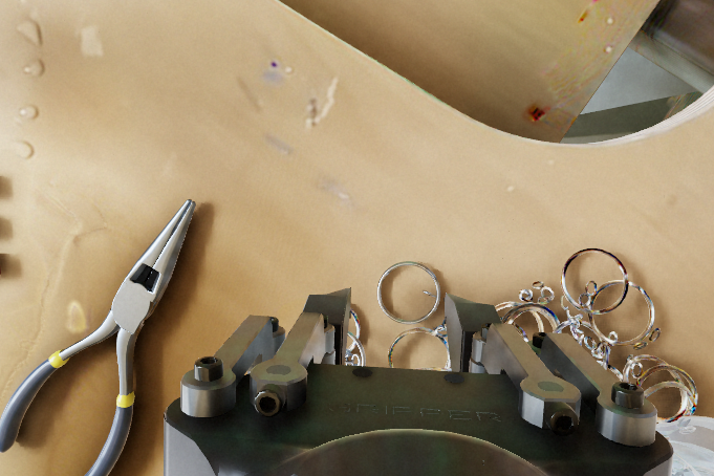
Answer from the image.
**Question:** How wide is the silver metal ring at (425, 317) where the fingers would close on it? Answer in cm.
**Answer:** Maybe 2.4 cm.

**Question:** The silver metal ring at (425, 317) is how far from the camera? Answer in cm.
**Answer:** Approximately 23.9 cm.

